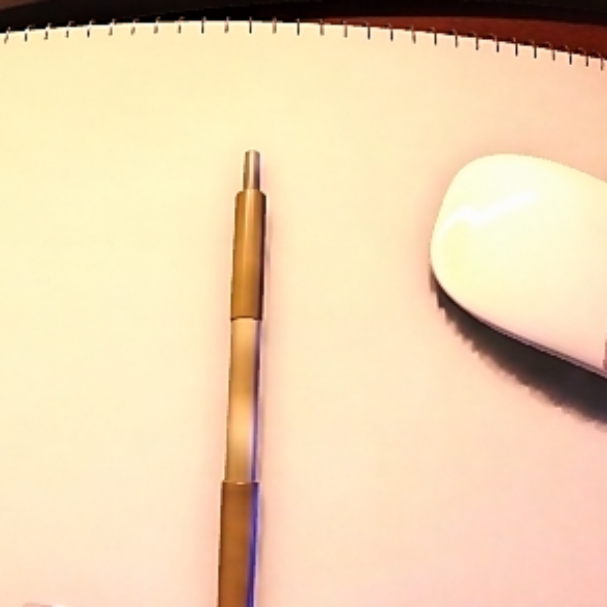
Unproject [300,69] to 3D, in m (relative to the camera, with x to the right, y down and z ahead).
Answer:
(0.000, -0.078, 0.168)

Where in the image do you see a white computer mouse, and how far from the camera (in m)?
(581, 296), 0.135 m

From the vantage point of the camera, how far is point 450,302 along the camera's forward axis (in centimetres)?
15.1

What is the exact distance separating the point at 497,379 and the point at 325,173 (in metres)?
0.080

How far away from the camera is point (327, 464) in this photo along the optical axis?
136 millimetres

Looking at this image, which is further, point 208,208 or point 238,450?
point 208,208

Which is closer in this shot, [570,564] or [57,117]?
[570,564]

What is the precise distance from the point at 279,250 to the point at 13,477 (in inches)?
3.87

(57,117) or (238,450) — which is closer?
(238,450)

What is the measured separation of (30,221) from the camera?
0.473 feet

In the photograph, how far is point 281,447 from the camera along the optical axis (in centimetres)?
13.6

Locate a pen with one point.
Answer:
(240, 452)

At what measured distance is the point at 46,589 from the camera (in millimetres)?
118

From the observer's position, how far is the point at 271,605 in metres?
0.124

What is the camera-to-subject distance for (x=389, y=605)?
127mm

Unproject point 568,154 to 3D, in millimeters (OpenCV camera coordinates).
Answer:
(96, -50, 170)

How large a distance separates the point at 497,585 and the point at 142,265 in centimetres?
13.6

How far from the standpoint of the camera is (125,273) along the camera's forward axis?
14.3cm

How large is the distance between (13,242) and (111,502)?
0.265 feet
